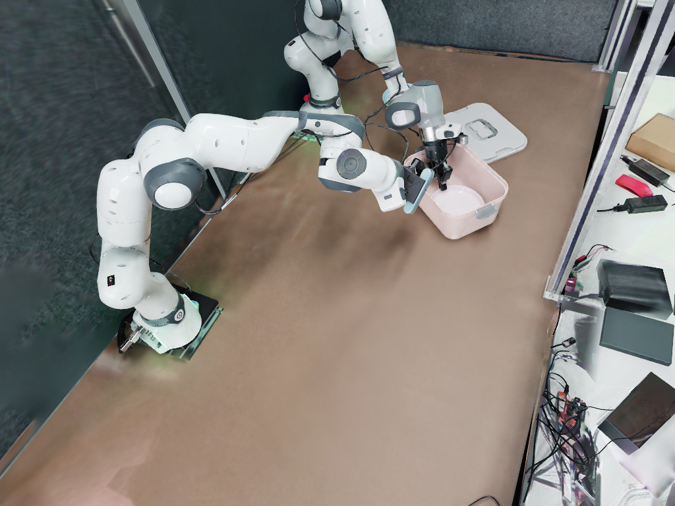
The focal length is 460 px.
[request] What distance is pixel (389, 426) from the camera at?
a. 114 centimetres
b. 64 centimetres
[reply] a.
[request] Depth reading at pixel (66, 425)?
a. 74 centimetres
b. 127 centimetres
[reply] b.
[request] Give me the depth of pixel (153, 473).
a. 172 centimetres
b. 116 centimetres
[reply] b.
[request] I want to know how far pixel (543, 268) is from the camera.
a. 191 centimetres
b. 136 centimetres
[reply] b.
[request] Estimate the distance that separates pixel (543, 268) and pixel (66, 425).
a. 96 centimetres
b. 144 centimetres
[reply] b.
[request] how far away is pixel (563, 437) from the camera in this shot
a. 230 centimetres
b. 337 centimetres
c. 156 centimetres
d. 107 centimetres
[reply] d.
